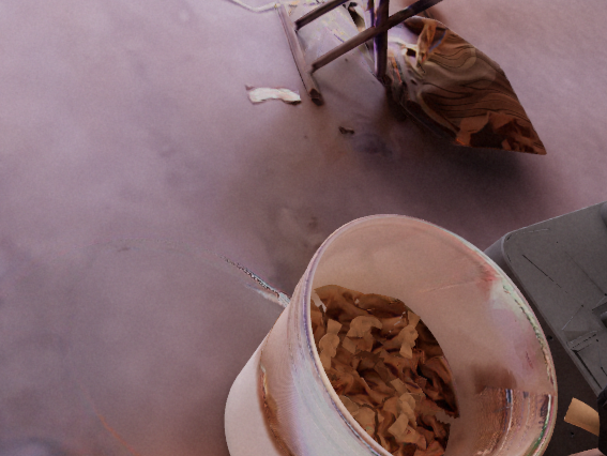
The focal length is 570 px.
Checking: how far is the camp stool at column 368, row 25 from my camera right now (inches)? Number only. 56.3
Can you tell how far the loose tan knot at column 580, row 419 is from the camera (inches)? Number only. 14.8
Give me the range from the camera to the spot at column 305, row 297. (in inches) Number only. 21.7
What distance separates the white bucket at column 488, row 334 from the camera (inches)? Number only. 28.3
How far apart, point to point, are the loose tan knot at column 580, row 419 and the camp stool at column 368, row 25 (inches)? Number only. 48.3
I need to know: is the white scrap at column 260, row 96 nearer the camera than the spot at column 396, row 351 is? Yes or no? No.
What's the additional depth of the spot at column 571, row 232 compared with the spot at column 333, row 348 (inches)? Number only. 10.7
